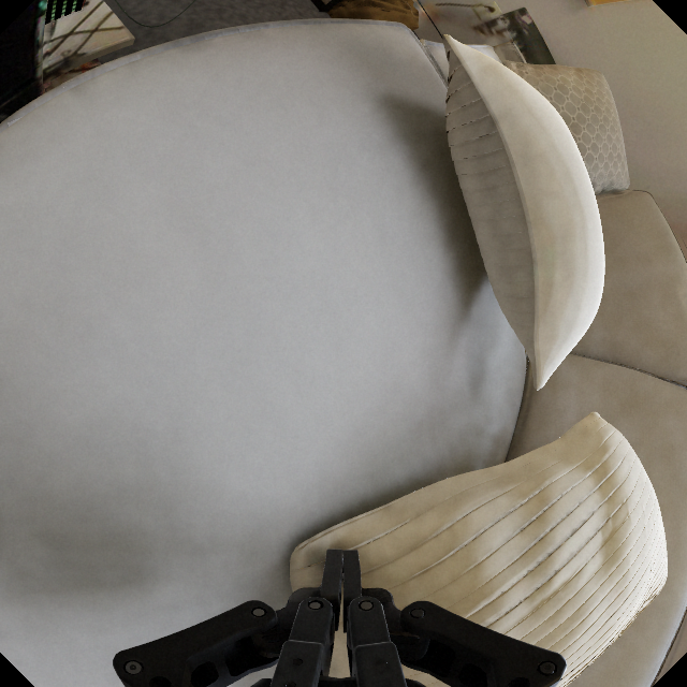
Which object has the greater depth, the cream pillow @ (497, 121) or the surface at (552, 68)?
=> The more distant is the surface at (552, 68).
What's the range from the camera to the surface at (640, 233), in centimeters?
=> 61.7 cm or so.
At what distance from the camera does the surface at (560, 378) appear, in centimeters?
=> Somewhere near 49.2 cm.
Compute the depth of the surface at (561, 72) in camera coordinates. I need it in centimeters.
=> It's 55.9 cm away.
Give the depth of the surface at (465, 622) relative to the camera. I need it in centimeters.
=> That's 6.8 cm.
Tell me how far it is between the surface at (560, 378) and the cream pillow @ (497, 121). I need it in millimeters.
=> Estimated: 498 mm.
